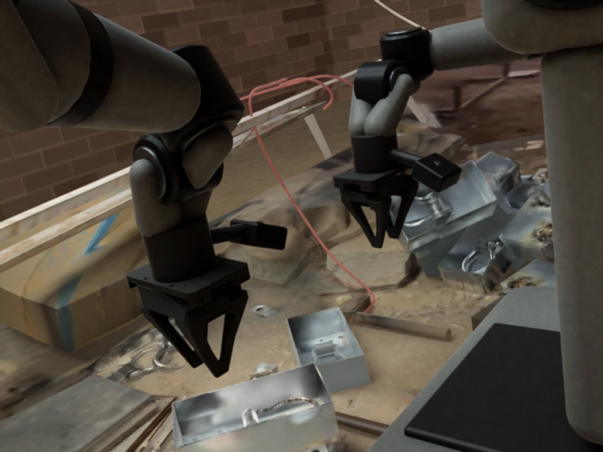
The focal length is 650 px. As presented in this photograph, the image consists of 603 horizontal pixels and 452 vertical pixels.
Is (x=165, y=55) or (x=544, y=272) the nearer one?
(x=165, y=55)

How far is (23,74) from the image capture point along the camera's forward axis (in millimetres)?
227

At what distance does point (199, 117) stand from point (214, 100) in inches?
0.64

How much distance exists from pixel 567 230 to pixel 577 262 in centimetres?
2.2

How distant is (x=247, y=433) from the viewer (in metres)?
0.73

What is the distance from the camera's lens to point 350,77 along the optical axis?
1.33m

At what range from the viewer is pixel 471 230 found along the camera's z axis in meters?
1.30

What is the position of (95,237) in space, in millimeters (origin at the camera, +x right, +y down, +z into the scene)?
(-383, 21, 1202)

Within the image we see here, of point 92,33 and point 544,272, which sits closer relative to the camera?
point 92,33

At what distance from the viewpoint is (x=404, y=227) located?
125.0 cm

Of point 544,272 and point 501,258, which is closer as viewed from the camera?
point 544,272

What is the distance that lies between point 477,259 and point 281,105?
0.49 metres

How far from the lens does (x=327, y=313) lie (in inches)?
45.03

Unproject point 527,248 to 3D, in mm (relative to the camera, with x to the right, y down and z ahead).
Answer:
(394, 39, 1129)

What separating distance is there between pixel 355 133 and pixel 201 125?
36.8cm

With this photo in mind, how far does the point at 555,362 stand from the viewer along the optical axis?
1.935 ft

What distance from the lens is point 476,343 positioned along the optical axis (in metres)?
0.65
